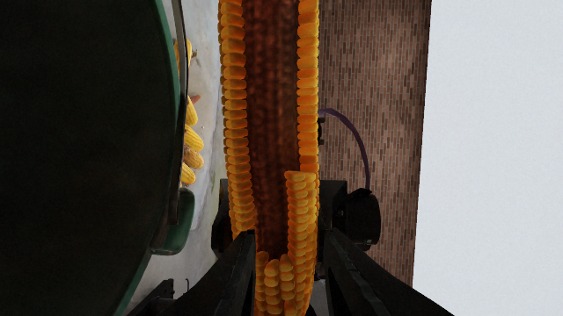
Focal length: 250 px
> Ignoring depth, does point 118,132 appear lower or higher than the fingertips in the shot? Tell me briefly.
In the shot, point 118,132 appears higher than the fingertips.
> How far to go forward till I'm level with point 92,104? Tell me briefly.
Point 92,104: 15.7cm.
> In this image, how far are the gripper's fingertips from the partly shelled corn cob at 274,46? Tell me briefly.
Approximately 8.3cm.
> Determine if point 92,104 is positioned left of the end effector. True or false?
True
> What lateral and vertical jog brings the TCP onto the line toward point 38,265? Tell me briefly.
17.9cm left and 7.9cm down to line up with point 38,265.
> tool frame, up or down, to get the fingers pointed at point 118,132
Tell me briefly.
Move the gripper down.
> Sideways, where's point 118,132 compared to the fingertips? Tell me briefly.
That's 15.2cm left.
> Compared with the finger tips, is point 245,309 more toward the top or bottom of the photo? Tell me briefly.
Point 245,309 is closer to the bottom edge than the finger tips.
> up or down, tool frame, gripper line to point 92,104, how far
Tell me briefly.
Around 1.4cm up, I think.
